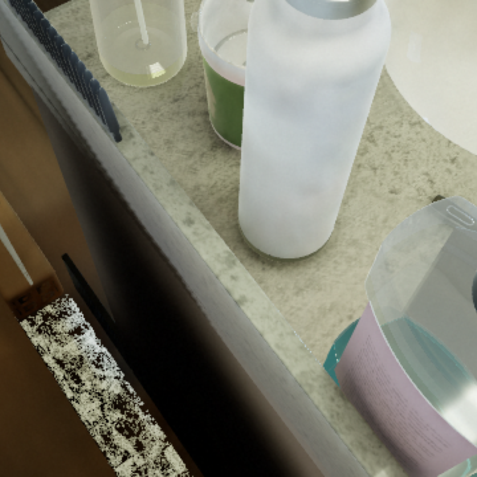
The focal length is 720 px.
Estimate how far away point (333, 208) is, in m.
0.486
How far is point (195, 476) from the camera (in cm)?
131.8
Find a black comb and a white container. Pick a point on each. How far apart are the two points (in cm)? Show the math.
Black comb: at (49, 40), depth: about 46.4 cm
White container: at (319, 131), depth: about 38.9 cm
Gap in the image plane: about 18.2 cm
Depth gap = 46.4 - 38.9 = 7.5 cm
Distance = sqrt(gap in the image plane^2 + depth gap^2) = sqrt(18.2^2 + 7.5^2) = 19.7 cm
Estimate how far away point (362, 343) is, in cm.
38.0
